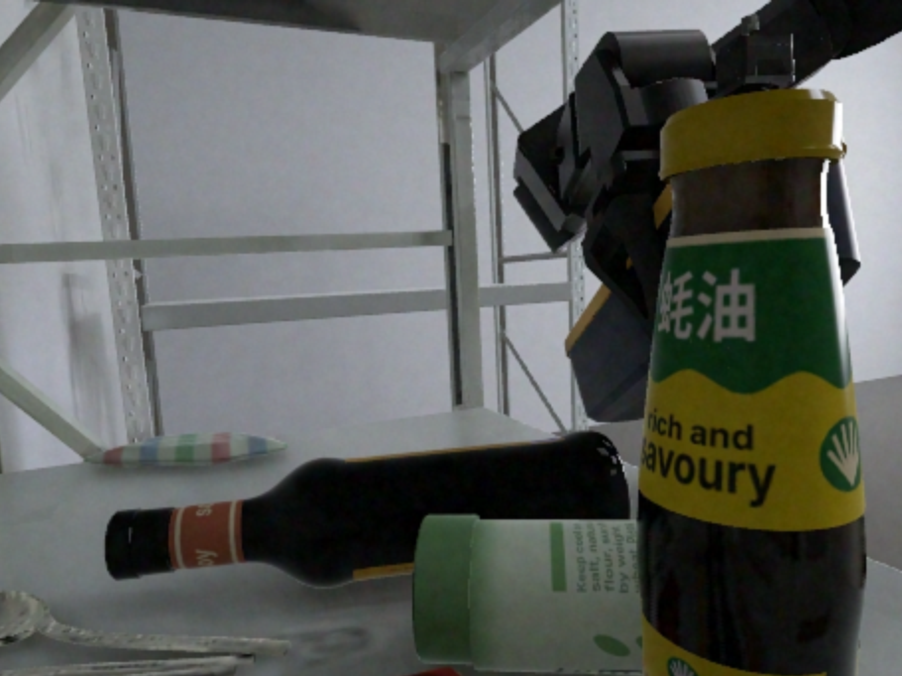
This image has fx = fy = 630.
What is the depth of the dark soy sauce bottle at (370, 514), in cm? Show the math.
Actual span ≈ 24.5 cm
Edge pixels: (105, 562), (624, 469)
Span in the image = √((624 - 105)² + (562 - 469)²) = 527 px
Depth = focal length × actual span / span in the image = 630 × 24.5 / 527 = 29.3 cm
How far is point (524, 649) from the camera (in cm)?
22.2
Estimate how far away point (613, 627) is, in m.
0.216
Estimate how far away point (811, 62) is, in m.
0.634
